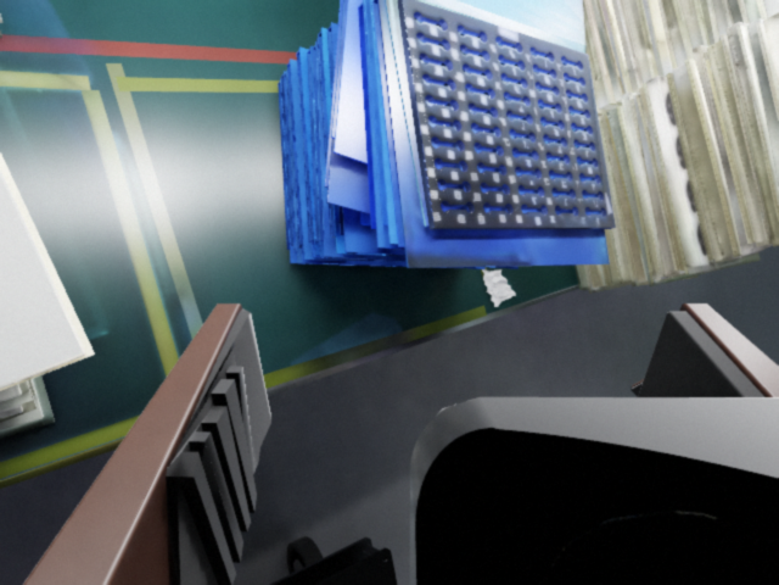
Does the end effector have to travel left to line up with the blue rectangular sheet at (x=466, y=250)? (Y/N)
N.
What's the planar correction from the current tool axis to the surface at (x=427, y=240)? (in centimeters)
2.5 centimeters to the right, then 15.5 centimeters down.
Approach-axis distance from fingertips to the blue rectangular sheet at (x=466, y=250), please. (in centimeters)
39.8 centimeters.
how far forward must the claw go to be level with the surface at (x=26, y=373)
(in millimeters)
122 millimeters.
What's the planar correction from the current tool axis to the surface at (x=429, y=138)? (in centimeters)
2.7 centimeters to the right, then 6.8 centimeters down.
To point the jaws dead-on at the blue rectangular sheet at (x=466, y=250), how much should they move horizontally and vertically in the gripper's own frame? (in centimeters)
6.9 centimeters to the right, then 17.5 centimeters down.
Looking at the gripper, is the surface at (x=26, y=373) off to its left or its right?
Left.
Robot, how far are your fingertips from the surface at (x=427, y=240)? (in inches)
16.2 inches.
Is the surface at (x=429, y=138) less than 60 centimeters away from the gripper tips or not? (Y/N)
Y.
